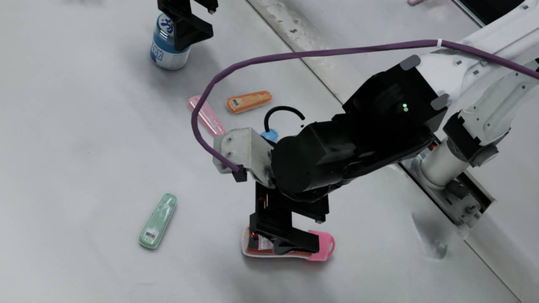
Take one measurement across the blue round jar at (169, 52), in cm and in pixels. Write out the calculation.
Physical size ≈ 6.5 cm
Endpoints: (151, 44), (186, 60)
Size in pixels = √((186 - 151)² + (60 - 44)²) = 38 px
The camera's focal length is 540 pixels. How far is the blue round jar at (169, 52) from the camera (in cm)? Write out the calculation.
Depth = focal length × physical size / size in pixels = 540 × 6.5 / 38 = 92.4 cm
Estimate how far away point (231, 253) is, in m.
0.777
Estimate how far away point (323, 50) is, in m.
0.561
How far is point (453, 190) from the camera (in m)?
0.953
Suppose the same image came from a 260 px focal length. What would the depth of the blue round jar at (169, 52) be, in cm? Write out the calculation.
Depth = focal length × physical size / size in pixels = 260 × 6.5 / 38 = 44.5 cm
